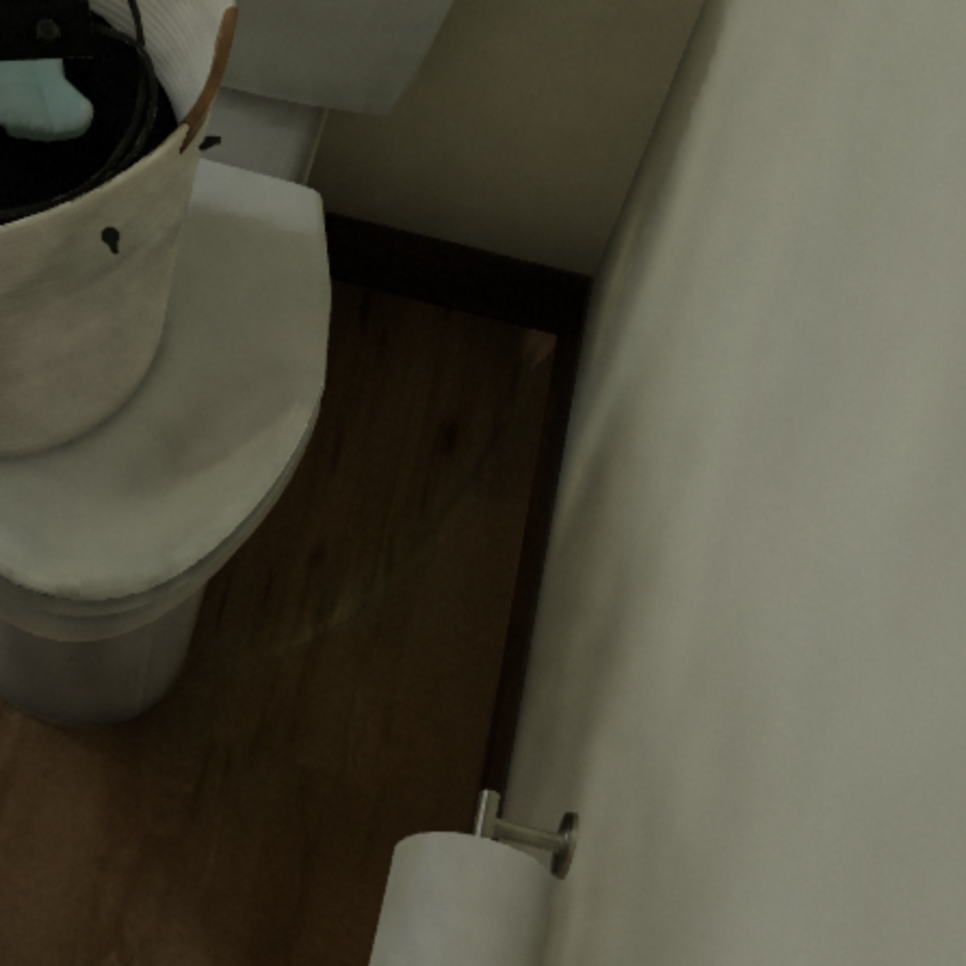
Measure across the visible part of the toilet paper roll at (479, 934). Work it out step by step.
Physical span ≈ 11.6 cm
Opposite edges: (379, 914), (541, 947)
Apparent span = √((541 - 379)² + (947 - 914)²) = 165 px
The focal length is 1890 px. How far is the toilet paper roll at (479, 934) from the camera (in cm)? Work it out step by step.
Distance from the camera = focal length × physical span / apparent span = 1890 × 11.6 / 165 = 132.9 cm
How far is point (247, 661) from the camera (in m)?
2.001
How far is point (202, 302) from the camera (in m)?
1.692
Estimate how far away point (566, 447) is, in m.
2.038
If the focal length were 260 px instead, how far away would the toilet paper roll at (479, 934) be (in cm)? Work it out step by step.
Distance from the camera = focal length × physical span / apparent span = 260 × 11.6 / 165 = 18.3 cm
